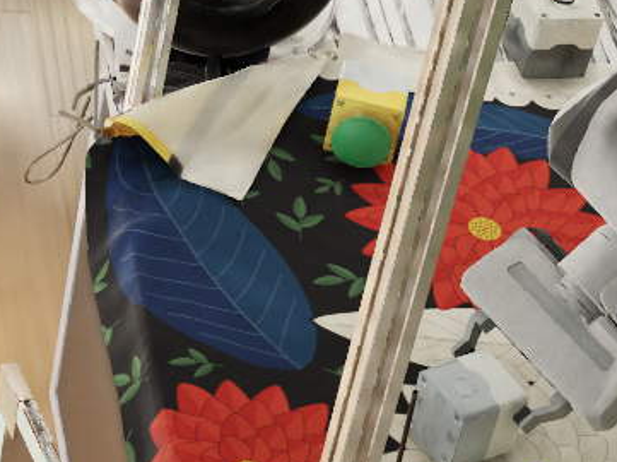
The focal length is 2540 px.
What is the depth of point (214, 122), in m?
2.499
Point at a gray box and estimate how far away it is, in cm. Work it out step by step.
Position in the image: (460, 390)
Edges: (450, 361), (486, 458)
Apparent span = √((486 − 450)² + (458 − 361)²) = 103 px
Physical span ≈ 9.3 cm
Depth = focal length × physical span / apparent span = 2540 × 9.3 / 103 = 229.3 cm
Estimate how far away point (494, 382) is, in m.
2.242
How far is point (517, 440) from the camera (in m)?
2.297
